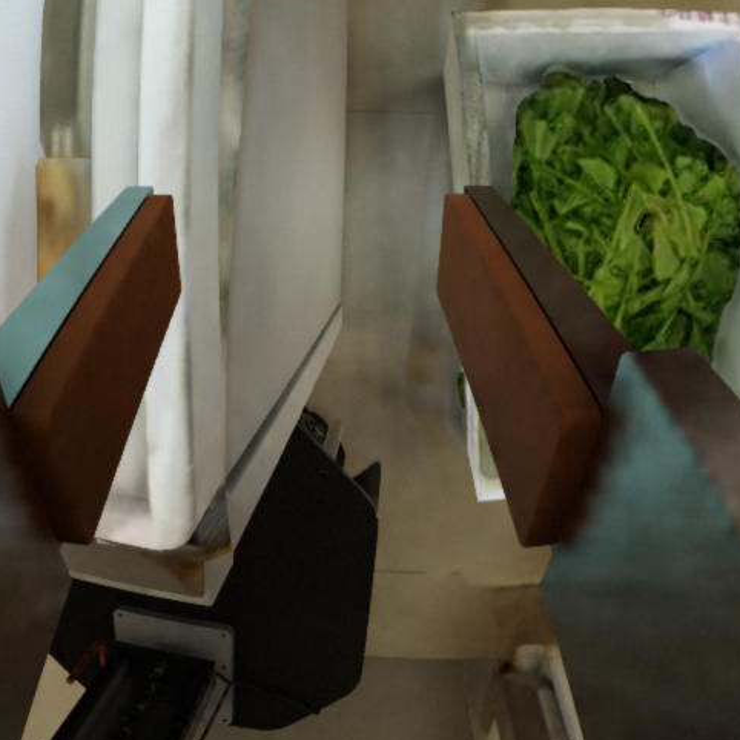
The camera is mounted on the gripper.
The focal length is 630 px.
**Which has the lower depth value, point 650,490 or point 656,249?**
Point 650,490

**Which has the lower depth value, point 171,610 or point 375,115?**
Point 171,610

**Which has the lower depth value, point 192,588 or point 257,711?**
Point 192,588

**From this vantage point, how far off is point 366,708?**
102.1 centimetres

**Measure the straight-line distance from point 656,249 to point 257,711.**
85.0 centimetres

